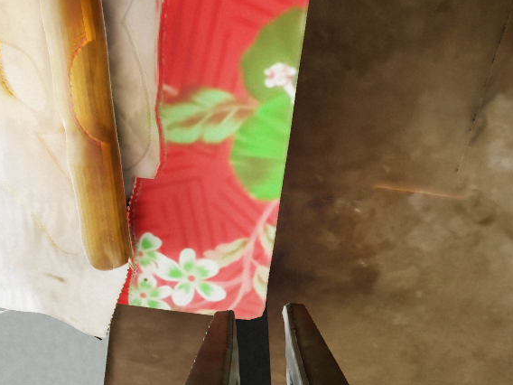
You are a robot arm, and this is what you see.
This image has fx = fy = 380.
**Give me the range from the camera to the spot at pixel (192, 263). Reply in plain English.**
The camera is 22.7 cm from the spot at pixel (192, 263).

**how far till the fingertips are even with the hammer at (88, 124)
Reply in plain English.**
Roughly 9.7 cm ahead of the tips.

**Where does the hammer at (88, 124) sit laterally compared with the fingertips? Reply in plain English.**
It's 7.2 cm left.

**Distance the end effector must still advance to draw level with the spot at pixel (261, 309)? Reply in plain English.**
9.2 cm ahead.

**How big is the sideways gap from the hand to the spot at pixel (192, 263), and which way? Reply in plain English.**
Just about 3.2 cm left.

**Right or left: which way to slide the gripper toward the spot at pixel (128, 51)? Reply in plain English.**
I'd say left.

